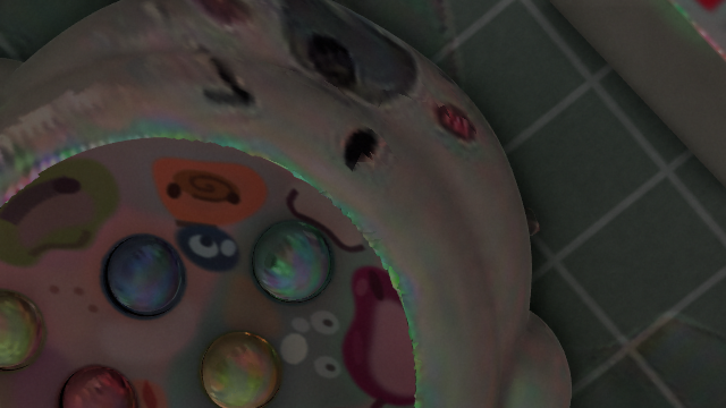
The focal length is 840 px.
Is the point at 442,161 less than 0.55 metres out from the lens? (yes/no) yes
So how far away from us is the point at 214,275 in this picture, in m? approximately 0.238 metres
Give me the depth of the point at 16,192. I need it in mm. approximately 238 millimetres
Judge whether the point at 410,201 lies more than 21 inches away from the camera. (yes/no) no
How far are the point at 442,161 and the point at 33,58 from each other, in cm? approximately 13.1 centimetres
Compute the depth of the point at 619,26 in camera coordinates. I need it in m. approximately 0.239 metres
